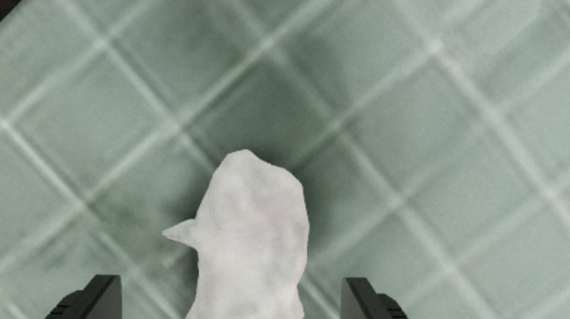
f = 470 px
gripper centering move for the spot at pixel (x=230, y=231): 0.0cm left, then 2.1cm up.
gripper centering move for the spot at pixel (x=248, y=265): 0.5cm right, then 1.0cm up.
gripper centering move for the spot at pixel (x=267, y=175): 1.2cm right, then 4.0cm up.
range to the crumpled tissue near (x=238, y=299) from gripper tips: 0.8cm.
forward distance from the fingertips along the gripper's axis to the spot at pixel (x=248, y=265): 0.8cm.
